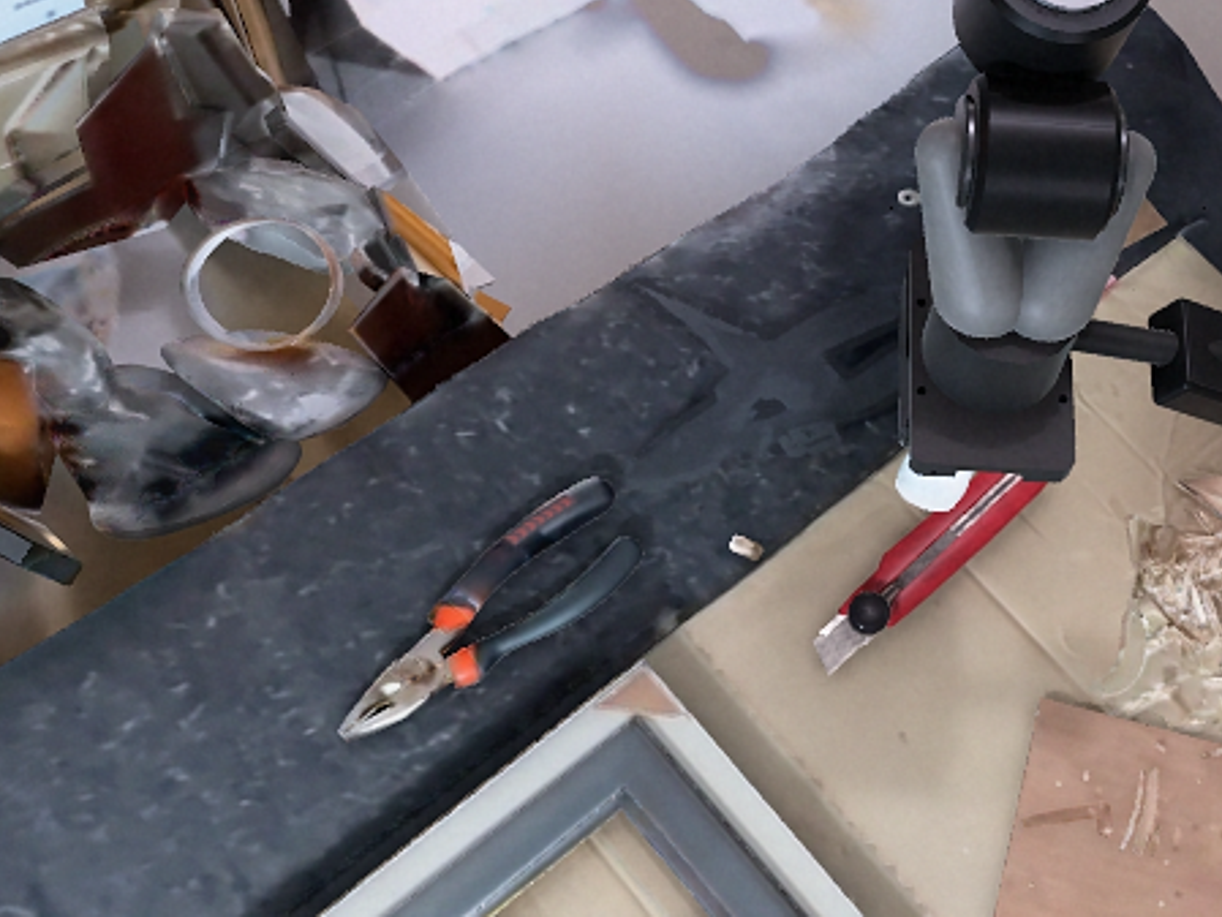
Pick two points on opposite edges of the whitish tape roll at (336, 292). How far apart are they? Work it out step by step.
True size ≈ 8.9 cm
Edge pixels: (180, 284), (342, 284)
Apparent size = 342 − 180 = 162 px
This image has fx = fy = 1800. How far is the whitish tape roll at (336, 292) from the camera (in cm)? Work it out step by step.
Distance = focal length × true size / apparent size = 1800 × 8.9 / 162 = 98.9 cm
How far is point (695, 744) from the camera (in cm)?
84.3
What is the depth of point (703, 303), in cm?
97.5
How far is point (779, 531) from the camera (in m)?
0.922
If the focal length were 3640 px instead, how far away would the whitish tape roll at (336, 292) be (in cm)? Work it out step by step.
Distance = focal length × true size / apparent size = 3640 × 8.9 / 162 = 200.0 cm
